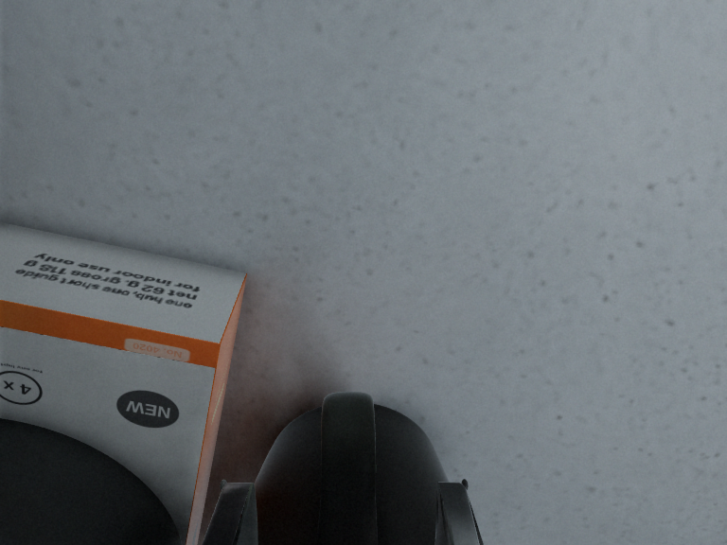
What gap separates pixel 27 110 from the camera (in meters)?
0.18

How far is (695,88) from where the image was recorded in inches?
6.95

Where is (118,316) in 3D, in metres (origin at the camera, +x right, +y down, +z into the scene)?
(-0.070, 0.013, 0.166)

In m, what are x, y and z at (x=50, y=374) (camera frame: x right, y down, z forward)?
(-0.092, 0.030, 0.171)

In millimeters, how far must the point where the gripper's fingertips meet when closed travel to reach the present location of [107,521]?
78

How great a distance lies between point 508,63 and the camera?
0.568 feet

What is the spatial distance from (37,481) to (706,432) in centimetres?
24.3

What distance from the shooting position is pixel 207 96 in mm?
177

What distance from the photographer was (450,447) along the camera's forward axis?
241 millimetres

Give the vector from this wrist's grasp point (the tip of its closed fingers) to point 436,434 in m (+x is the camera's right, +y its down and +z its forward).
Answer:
(0.034, 0.008, 0.098)

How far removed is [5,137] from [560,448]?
0.23 m

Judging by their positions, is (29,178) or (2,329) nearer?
(2,329)

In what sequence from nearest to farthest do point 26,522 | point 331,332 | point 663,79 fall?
point 26,522 < point 663,79 < point 331,332

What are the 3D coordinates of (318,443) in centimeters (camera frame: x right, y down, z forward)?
(-1.6, 6.0, 20.3)

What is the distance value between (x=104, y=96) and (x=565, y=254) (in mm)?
158

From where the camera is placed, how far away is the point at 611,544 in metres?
0.27

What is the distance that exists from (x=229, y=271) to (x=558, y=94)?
0.12 metres

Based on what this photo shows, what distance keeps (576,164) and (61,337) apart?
0.540 feet

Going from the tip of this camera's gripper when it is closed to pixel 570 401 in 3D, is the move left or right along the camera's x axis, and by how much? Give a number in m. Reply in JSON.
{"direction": "right", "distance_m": 0.086}

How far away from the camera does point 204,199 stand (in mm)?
192

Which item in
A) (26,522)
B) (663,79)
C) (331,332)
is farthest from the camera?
(331,332)

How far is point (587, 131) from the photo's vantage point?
0.18 metres

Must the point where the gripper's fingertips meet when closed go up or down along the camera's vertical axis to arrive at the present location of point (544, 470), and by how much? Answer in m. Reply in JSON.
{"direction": "down", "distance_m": 0.025}

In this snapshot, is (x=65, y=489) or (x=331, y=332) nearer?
(x=65, y=489)

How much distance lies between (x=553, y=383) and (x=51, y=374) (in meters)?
0.17

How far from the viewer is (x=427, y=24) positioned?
16.8 centimetres
